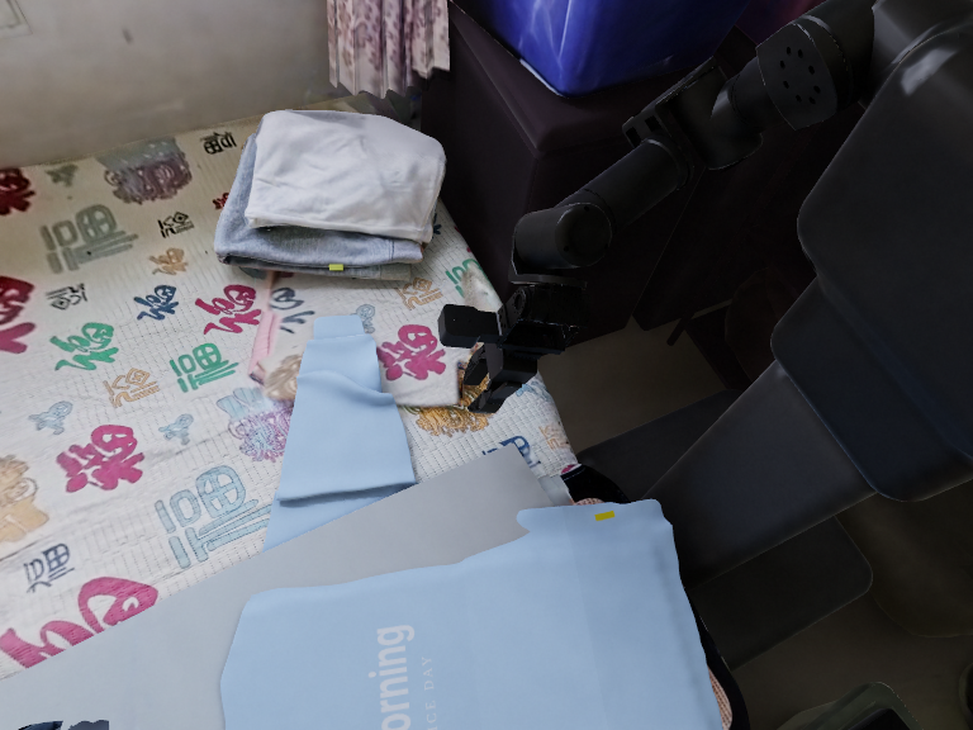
Question: how wide the white folded garment located at (388, 165) is?
[A] 219.0 centimeters
[B] 64.7 centimeters
[C] 119.1 centimeters
[D] 35.2 centimeters
Answer: D

Question: I'd like to know the distance between the white folded garment located at (388, 165) and the grey board located at (117, 681).
[A] 56.1 centimeters
[B] 91.0 centimeters
Answer: B

Question: whats closer to the camera the grey board or the white folded garment located at (388, 165)
[A] the grey board
[B] the white folded garment
Answer: A

